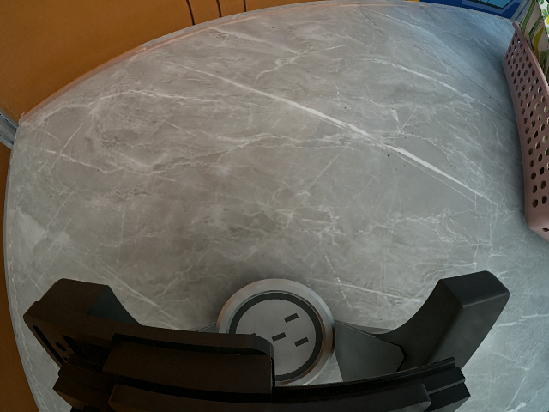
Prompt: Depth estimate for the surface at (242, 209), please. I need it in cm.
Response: 19 cm.

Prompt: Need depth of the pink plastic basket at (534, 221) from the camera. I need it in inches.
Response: 6 in.

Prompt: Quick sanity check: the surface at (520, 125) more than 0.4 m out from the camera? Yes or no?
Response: No.

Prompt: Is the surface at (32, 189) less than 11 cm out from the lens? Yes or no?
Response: No.

